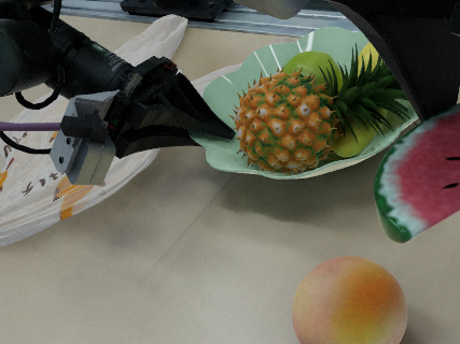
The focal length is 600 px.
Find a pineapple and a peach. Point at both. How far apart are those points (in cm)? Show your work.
Pineapple: pixel (279, 103), depth ~ 50.2 cm
Peach: pixel (333, 326), depth ~ 37.0 cm
Difference across the image ~ 16.0 cm
Depth difference = 50.2 - 37.0 = 13.2 cm
Total distance = sqrt(difference across the image**2 + depth difference**2) = sqrt(16.0**2 + 13.2**2) = 20.7 cm
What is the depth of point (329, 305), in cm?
37.3
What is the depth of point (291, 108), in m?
0.500
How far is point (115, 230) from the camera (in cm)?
59.2
